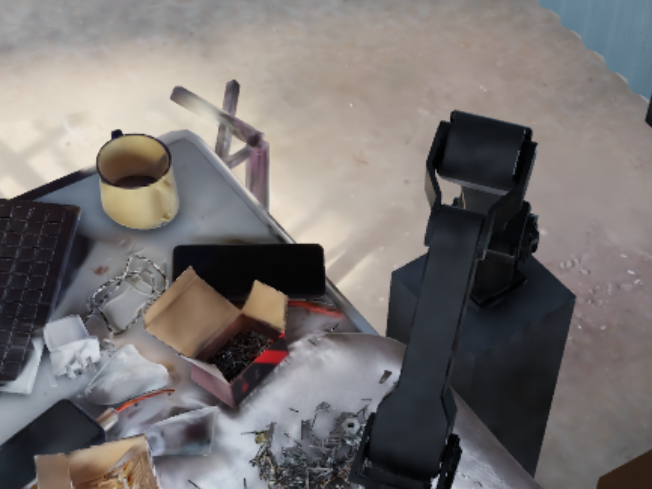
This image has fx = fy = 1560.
Give me the depth of the white charger plug at [67, 349]. Measure in centimetres.
Answer:
155 cm
Give me the depth of the red-black box at [182, 318]. Measure in centimetres.
Answer:
158 cm
Give me the depth of point [207, 447]. Measure in centimetres.
Answer:
151 cm
Give me the depth of the yellow enamel mug at [154, 191]. Measure in centimetres.
Answer:
166 cm
Give me the depth of point [515, 139]. Measure in centimetres.
Answer:
128 cm
Give me the depth of point [60, 432]. Measure in centimetres.
Answer:
150 cm
